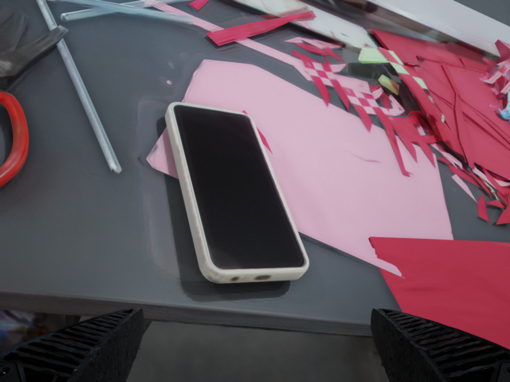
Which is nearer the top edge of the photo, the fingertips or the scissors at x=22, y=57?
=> the scissors at x=22, y=57
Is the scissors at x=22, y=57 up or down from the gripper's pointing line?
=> up
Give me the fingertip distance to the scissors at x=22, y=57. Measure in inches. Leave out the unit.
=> 11.0
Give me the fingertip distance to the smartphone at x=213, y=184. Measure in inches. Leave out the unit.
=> 6.3
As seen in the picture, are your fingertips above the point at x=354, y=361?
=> yes
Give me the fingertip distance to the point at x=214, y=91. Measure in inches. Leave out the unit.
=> 11.3
